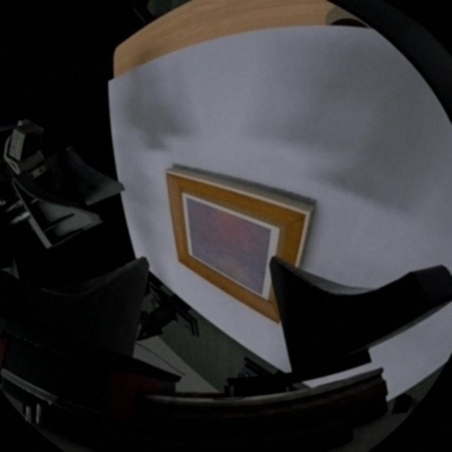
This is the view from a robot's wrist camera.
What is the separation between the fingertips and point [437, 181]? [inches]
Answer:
8.0
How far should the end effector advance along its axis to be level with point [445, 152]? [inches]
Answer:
1.0
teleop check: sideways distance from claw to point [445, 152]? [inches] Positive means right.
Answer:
7.7
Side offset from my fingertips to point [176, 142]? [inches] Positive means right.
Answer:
-2.3
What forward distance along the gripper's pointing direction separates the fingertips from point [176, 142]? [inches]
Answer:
9.3
